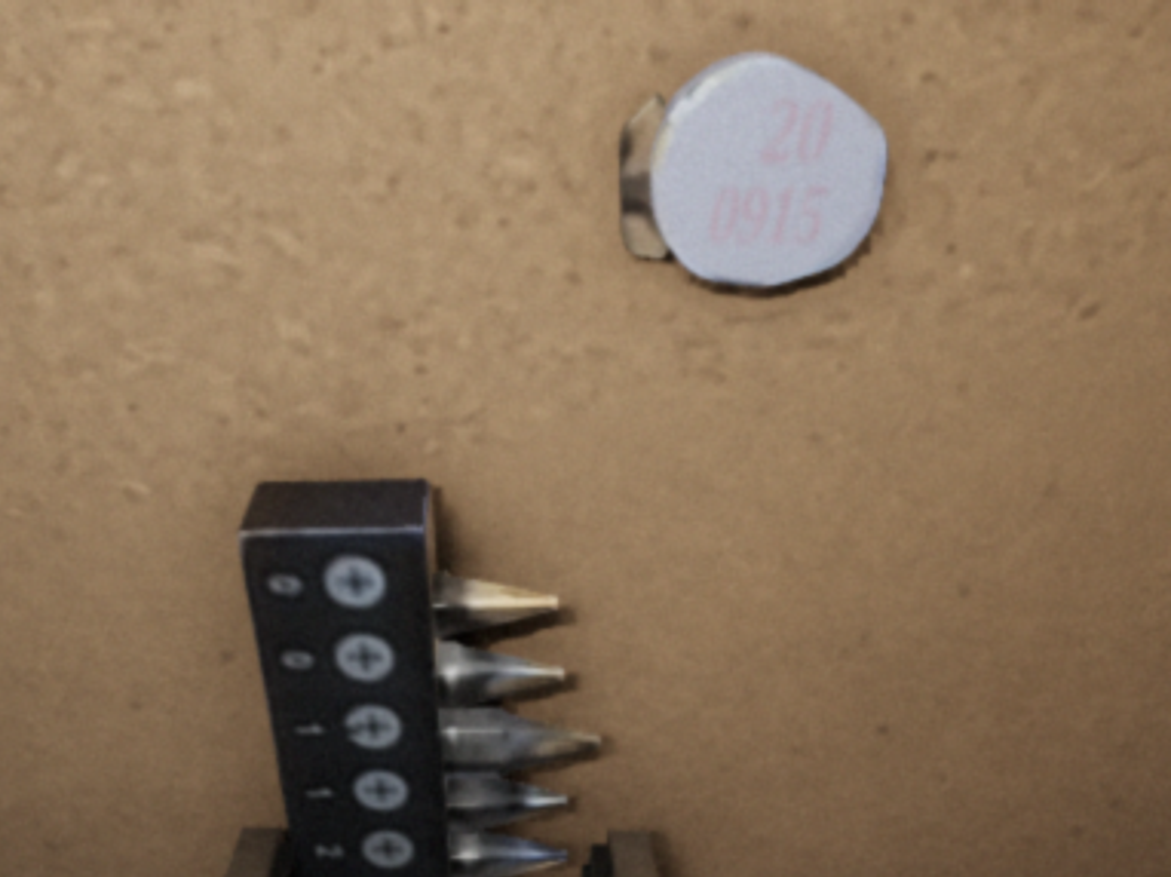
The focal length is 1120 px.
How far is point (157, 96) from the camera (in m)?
0.09
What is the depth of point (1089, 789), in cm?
13.4
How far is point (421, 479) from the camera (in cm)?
10.5
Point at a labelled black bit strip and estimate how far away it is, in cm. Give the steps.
Position in the image: (396, 731)
Edges: (285, 805), (591, 751)
Size in pixels = sqrt((591 - 285)**2 + (805 - 751)**2) = 311 px
True size ~ 3.2 cm
Depth = focal length * true size / size in pixels = 1120 * 3.2 / 311 = 11.5 cm
